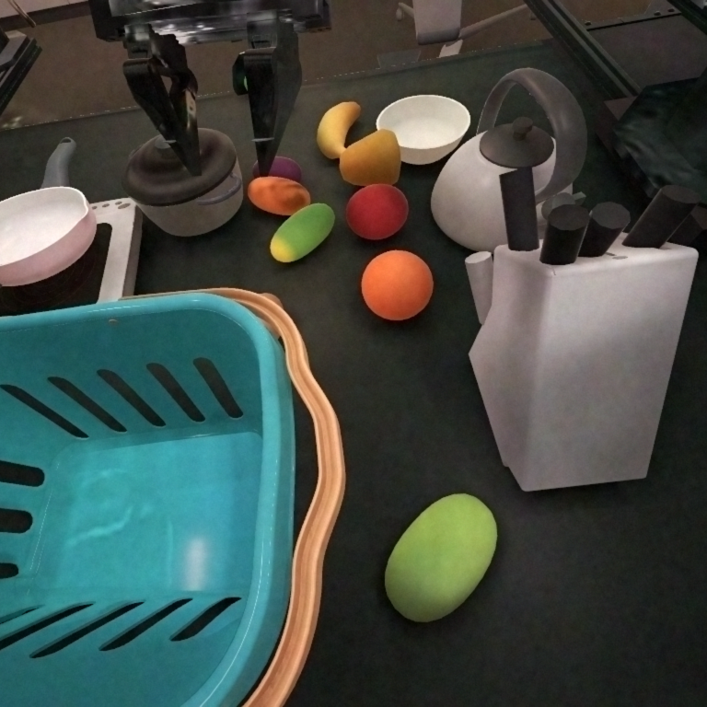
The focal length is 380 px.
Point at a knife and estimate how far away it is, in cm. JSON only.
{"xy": [658, 219], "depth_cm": 17.0}
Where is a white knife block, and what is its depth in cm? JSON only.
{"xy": [555, 402], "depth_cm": 20.2}
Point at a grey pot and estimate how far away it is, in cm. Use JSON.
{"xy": [205, 206], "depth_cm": 36.7}
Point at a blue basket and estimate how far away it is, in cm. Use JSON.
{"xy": [150, 490], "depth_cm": 28.0}
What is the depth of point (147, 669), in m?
0.146
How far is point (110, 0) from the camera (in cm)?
23.9
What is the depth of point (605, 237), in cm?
16.6
